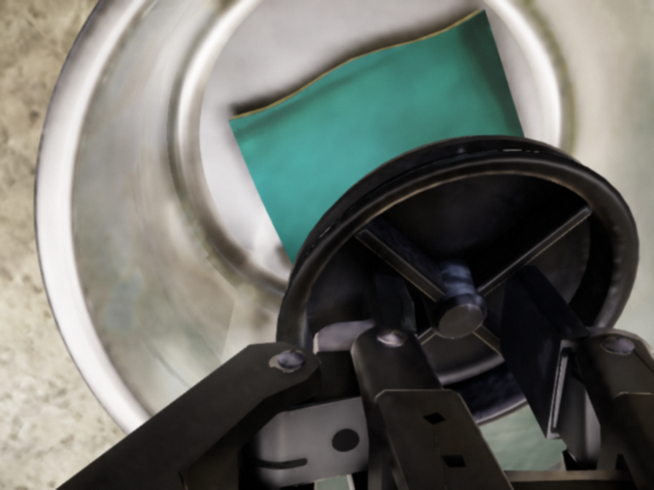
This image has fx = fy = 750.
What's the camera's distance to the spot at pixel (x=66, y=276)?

Depth: 20.2 cm.

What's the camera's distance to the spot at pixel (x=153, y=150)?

Depth: 30.3 cm.

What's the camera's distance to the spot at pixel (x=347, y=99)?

Depth: 31.0 cm.

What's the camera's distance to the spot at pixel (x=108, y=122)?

Depth: 21.5 cm.

